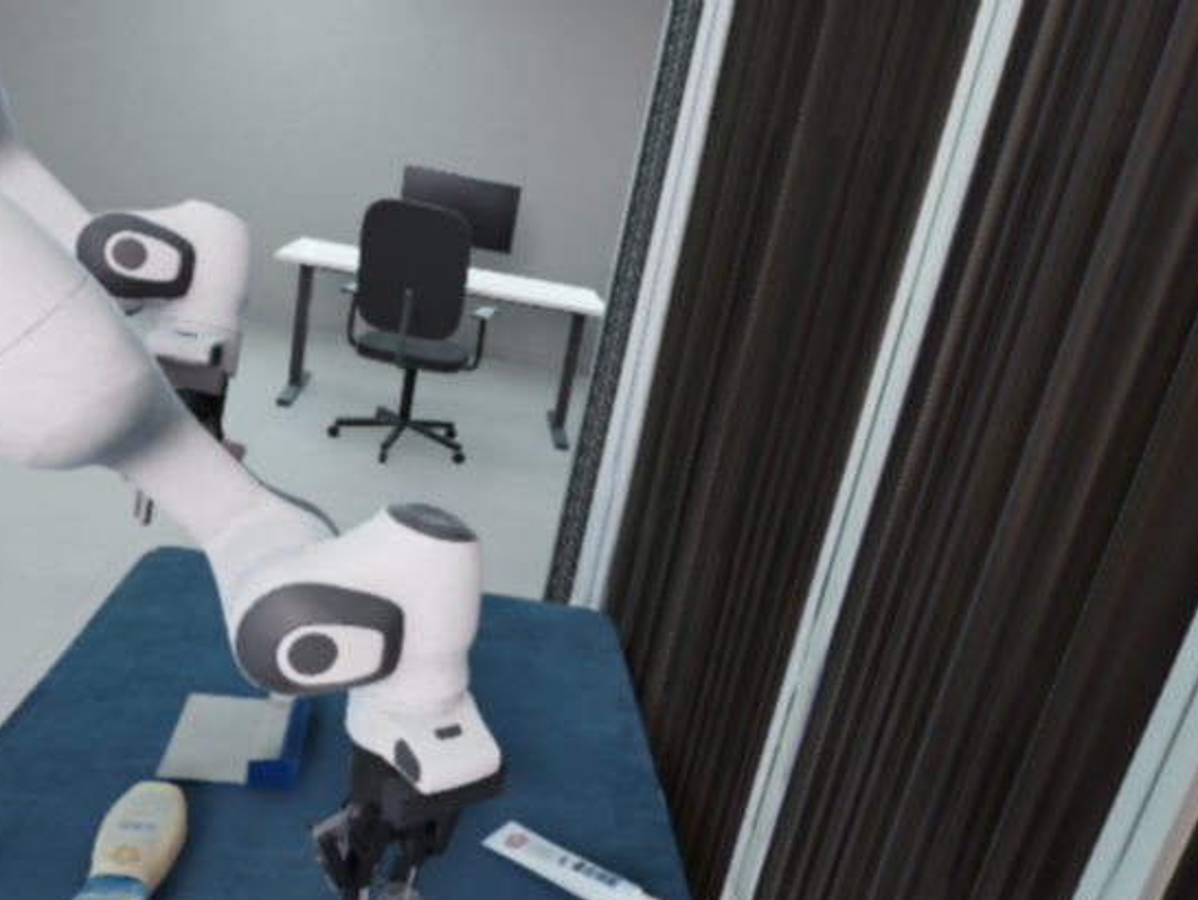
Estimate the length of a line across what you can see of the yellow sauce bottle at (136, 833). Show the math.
True size ≈ 7.1 cm
Edges: (103, 821), (179, 850)
Size in pixels = √((179 - 103)² + (850 - 821)²) = 81 px
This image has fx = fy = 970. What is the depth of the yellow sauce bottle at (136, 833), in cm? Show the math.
Distance = focal length · true size / size in pixels = 970 · 7.1 / 81 = 85.0 cm
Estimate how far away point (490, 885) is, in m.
0.927
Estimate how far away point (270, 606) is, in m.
0.628
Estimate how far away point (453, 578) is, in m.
0.674
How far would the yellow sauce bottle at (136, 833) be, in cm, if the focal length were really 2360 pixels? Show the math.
Distance = focal length · true size / size in pixels = 2360 · 7.1 / 81 = 206.9 cm
